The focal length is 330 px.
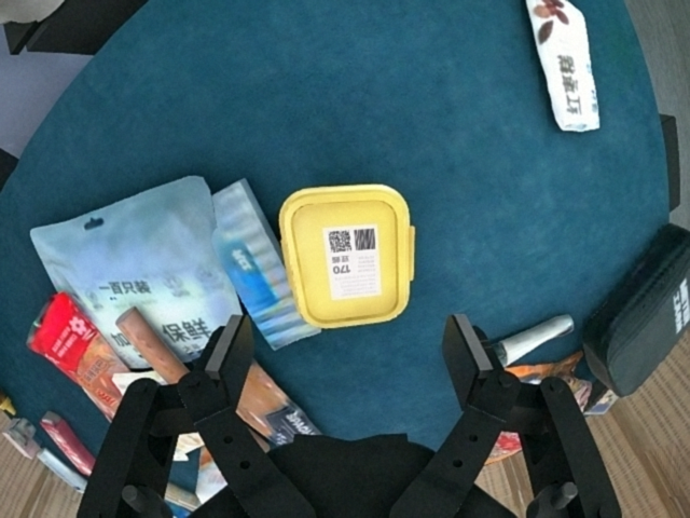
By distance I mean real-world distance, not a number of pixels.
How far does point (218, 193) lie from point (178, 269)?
7.5 centimetres

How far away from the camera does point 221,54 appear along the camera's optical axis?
7.54 inches

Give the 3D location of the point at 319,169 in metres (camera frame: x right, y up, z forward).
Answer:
(-0.018, 0.064, 0.230)

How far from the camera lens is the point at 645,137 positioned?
20.4 centimetres

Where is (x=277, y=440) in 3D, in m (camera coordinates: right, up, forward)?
(-0.080, -0.215, 0.341)

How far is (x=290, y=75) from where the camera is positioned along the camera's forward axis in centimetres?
20.0

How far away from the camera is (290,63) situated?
19.7 centimetres

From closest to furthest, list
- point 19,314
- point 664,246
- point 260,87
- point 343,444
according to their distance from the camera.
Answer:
1. point 343,444
2. point 260,87
3. point 664,246
4. point 19,314

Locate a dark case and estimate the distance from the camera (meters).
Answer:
(626, 337), 0.227 meters

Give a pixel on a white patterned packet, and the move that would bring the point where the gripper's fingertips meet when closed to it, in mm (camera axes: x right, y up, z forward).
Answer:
[569,45], offset (163, 185, 20)

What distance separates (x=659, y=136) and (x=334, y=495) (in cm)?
38.5

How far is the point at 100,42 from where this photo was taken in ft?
0.836

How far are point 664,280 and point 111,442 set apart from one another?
40.8cm

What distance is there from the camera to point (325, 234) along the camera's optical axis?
192mm

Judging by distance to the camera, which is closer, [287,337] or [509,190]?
[509,190]

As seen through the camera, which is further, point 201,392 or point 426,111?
point 426,111

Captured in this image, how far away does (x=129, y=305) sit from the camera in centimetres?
26.4

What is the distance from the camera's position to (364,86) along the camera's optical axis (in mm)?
204

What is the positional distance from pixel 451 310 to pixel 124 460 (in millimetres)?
269
